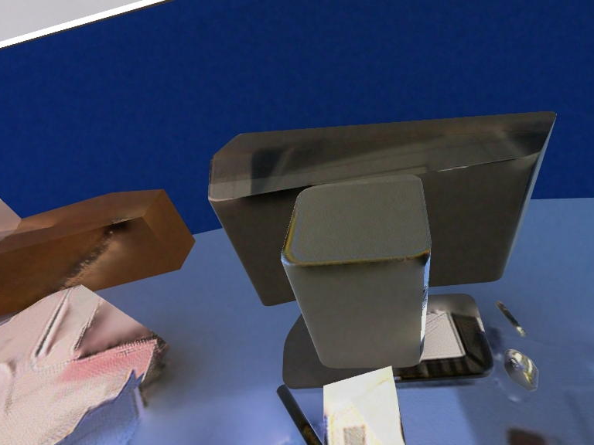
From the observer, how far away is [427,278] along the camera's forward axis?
285 mm

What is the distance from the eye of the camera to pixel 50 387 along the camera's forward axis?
46.6 cm

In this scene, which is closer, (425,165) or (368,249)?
(368,249)

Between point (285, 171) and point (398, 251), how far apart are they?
7.51 inches

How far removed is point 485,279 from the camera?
1.477ft

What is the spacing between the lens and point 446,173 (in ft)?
1.113

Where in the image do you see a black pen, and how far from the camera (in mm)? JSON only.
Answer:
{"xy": [302, 429], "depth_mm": 358}

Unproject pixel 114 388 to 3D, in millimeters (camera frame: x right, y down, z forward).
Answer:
(-248, 226, 438)

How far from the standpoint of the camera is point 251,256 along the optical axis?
0.435m

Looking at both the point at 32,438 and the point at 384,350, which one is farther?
the point at 32,438

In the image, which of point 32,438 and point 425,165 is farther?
point 32,438

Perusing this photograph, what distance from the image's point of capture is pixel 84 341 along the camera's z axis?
0.504 metres

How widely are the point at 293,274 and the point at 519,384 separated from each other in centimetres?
28.0

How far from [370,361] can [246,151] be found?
325mm

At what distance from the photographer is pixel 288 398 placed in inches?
15.20

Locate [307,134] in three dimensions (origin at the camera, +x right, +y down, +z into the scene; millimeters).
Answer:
(16, -128, 463)

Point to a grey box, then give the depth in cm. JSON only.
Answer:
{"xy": [365, 309], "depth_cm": 31.1}

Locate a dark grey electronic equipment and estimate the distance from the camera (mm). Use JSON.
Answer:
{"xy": [462, 212], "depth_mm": 373}

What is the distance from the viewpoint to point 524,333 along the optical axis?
0.363 metres

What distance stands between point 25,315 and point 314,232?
612mm
